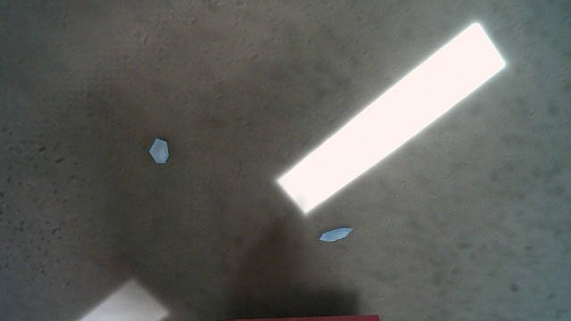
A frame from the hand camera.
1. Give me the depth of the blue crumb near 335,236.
17.1 centimetres.
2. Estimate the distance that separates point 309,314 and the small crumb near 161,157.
8.5 centimetres.
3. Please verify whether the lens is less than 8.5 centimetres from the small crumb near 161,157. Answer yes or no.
No.
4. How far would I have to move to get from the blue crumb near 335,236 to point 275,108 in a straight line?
5.3 centimetres.
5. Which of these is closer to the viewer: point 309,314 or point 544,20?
Point 544,20.
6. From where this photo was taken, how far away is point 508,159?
16.7 centimetres.
